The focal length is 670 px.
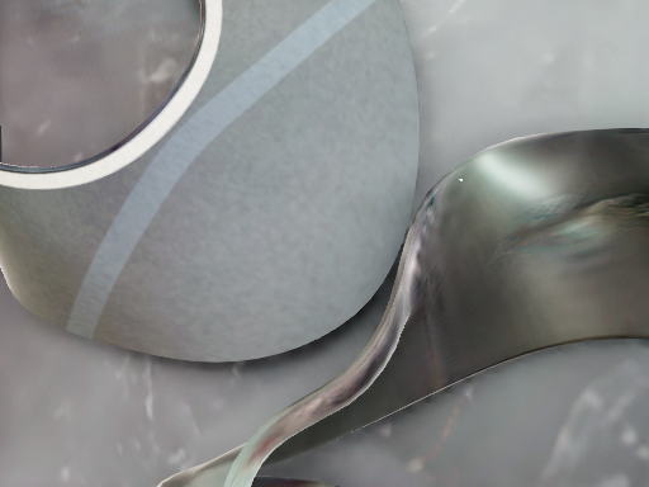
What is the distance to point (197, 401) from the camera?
0.748 feet

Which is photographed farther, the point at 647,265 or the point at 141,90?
the point at 141,90

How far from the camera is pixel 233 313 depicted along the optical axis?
0.21m

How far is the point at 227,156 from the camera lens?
0.674ft

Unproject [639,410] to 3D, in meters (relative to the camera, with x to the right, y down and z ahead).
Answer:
(0.091, 0.048, 0.192)

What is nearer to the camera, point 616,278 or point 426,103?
point 616,278

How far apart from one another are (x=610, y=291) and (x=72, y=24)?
207 millimetres

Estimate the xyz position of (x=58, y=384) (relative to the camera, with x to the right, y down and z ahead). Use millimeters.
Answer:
(-96, 51, 242)

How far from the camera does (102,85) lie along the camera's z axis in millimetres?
243

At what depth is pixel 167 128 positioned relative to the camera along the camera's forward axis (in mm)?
206

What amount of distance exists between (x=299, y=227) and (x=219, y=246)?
0.03 metres

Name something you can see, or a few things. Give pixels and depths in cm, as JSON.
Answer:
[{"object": "dark grey curved band", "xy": [242, 142], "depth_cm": 20.6}]

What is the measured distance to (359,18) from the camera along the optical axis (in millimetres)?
211

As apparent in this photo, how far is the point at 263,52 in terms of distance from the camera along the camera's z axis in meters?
0.21

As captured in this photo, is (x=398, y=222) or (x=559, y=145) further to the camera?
(x=398, y=222)

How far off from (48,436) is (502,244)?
17.5 cm

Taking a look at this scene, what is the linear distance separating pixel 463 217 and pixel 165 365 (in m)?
0.12

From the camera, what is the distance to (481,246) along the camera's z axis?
18.8 cm
